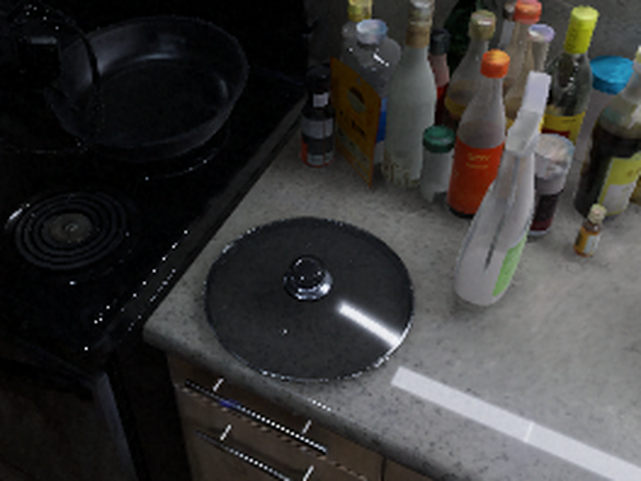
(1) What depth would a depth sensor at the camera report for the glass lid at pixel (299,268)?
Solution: I'd estimate 1000 mm.
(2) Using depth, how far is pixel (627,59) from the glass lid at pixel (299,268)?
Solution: Looks like 538 mm.
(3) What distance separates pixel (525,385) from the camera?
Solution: Roughly 967 mm.
